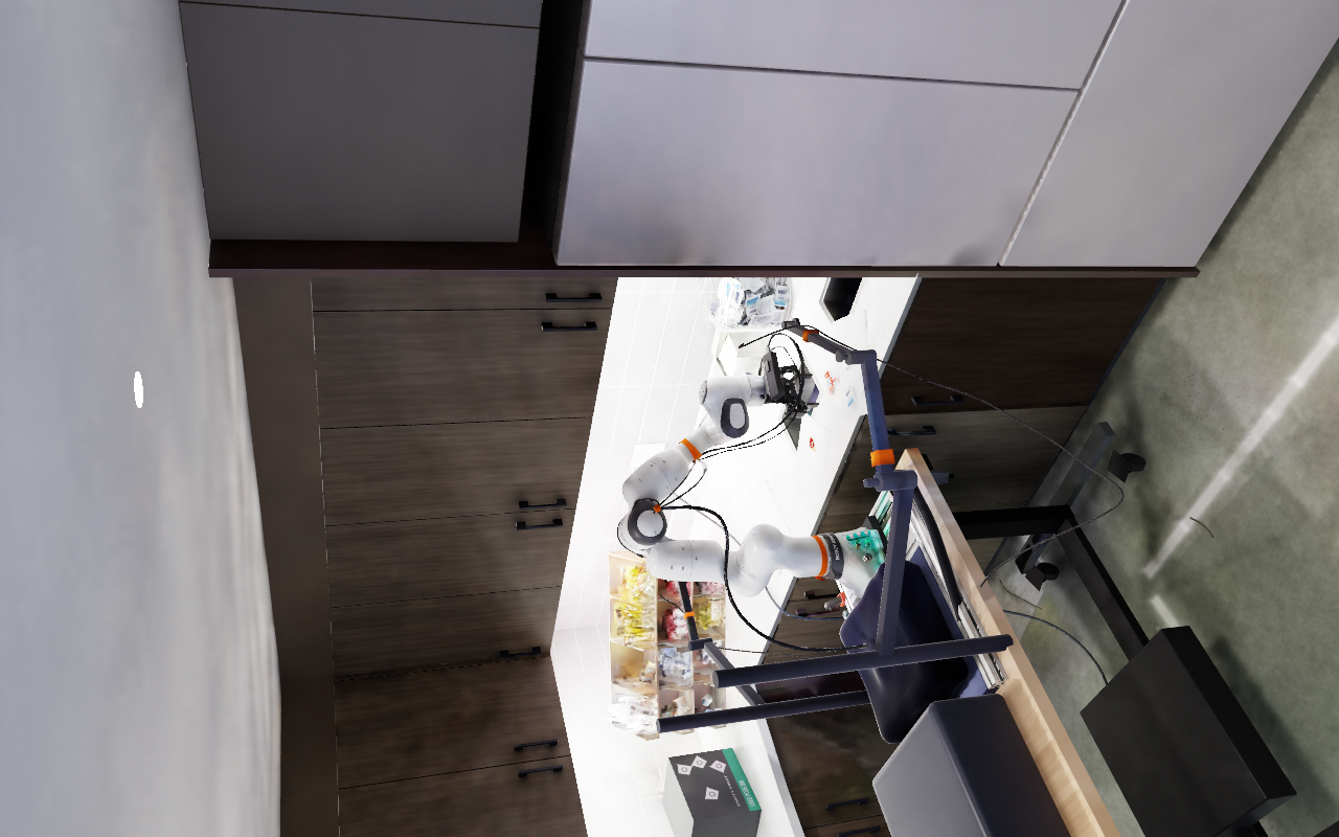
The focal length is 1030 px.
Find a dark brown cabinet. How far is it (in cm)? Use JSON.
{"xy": [514, 621], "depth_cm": 378.8}
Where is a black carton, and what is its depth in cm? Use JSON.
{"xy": [734, 810], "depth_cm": 358.0}
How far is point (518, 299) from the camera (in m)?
2.78
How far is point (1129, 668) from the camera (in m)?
2.73
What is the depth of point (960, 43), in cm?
205.6
